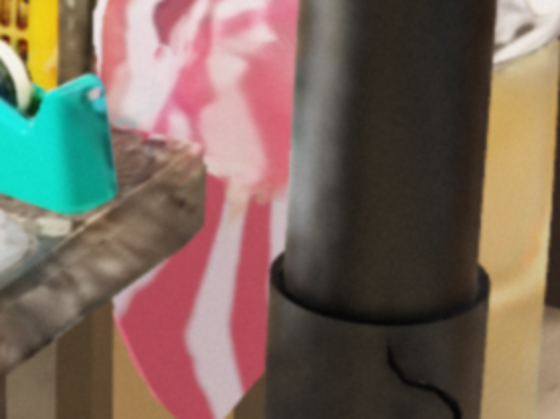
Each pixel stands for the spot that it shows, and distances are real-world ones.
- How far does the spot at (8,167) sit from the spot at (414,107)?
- 0.65 m
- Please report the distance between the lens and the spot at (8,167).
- 3.18 m
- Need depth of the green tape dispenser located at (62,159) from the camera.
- 3.14 m
